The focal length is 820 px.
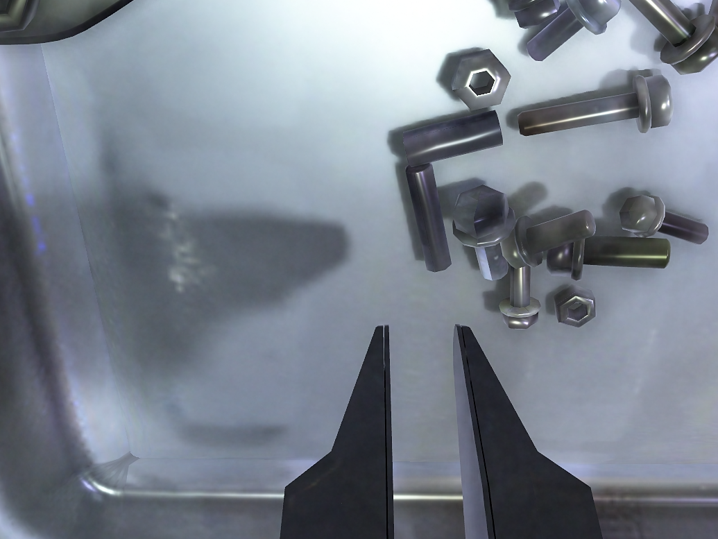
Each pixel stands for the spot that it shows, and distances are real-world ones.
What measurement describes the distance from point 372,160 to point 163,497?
9.2cm

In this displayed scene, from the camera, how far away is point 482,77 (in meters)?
0.129

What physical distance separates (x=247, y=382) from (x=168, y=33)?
0.069m

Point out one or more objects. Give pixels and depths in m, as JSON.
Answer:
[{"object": "small silver screw", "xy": [587, 11], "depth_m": 0.116}, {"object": "short thick metal pin", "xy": [488, 137], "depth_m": 0.128}, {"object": "tiny screw", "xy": [682, 33], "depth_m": 0.118}, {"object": "stubby flange bolt", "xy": [484, 207], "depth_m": 0.132}]

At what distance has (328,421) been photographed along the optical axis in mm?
168

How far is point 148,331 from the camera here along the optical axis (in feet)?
0.513

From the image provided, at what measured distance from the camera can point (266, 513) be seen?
179 mm

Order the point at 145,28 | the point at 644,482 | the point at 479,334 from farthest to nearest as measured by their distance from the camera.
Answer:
1. the point at 644,482
2. the point at 479,334
3. the point at 145,28

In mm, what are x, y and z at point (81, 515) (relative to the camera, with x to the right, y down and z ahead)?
(-59, 53, 176)

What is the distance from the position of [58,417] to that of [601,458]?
11.3 cm

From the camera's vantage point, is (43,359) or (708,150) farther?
(43,359)

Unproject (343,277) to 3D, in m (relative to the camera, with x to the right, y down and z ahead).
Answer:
(-0.003, 0.002, 0.149)

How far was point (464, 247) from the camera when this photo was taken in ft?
0.477

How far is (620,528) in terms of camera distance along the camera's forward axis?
17.7cm

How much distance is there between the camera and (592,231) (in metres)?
0.129

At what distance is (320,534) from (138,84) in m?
0.079

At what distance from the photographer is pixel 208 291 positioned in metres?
0.151

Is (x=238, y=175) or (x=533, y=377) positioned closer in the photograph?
(x=238, y=175)
